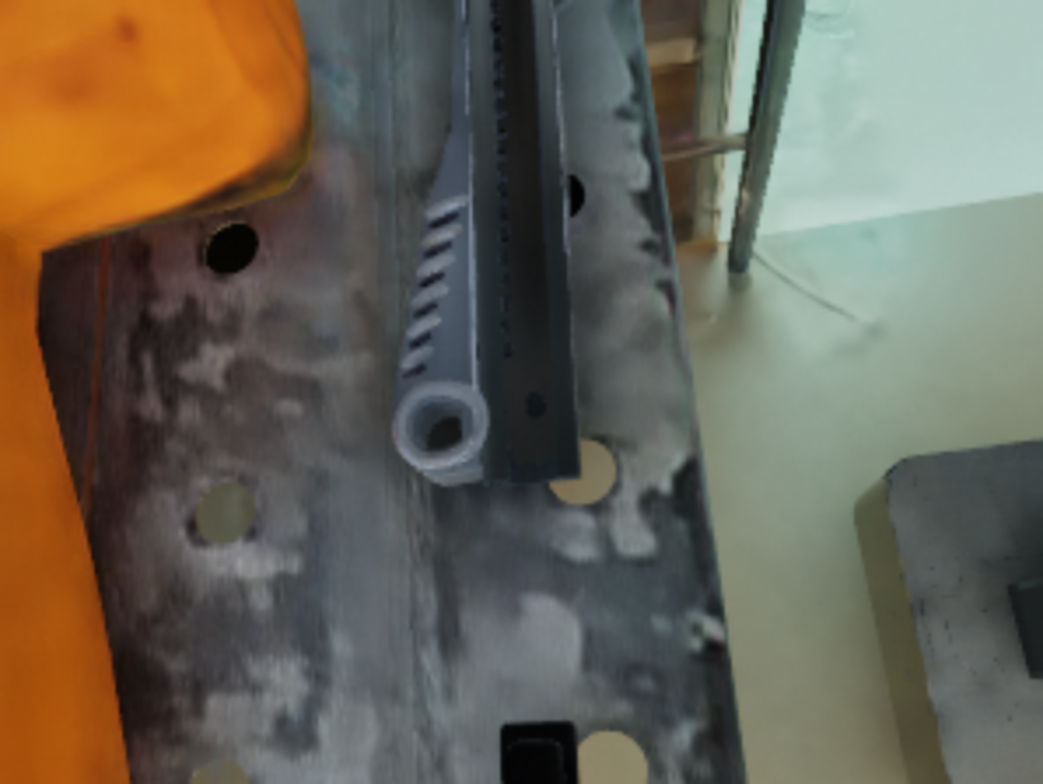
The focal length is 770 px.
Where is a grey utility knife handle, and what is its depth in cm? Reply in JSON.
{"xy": [460, 211], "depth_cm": 14.1}
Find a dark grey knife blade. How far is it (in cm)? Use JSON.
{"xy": [526, 222], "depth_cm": 13.9}
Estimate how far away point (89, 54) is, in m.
0.112
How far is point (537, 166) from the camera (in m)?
0.141
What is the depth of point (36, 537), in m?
0.118
